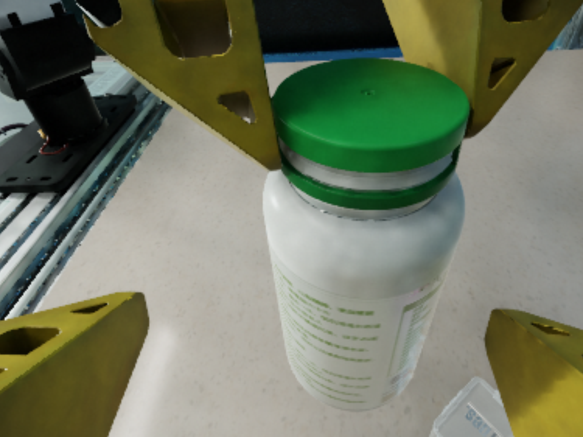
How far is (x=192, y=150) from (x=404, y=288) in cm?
37.2

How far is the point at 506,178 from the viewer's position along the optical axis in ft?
1.066

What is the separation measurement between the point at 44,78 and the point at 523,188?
1.563ft

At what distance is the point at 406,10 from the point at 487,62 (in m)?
0.032

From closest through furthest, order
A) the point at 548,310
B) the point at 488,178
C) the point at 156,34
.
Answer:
the point at 156,34
the point at 548,310
the point at 488,178

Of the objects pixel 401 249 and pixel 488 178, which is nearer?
pixel 401 249

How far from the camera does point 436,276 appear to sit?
78 mm

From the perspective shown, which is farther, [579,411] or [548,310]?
[548,310]

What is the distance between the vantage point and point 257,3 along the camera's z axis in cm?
56.5

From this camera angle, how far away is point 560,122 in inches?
14.94

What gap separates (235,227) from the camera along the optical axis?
31.5cm

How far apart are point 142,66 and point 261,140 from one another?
2.2cm

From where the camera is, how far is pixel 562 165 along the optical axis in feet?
1.081

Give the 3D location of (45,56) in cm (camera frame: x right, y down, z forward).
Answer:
(-23.3, -16.2, 32.0)

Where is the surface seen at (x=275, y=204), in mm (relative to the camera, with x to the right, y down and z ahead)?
(-3, -5, 78)

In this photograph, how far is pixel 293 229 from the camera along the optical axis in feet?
0.243

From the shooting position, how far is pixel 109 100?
18.89 inches
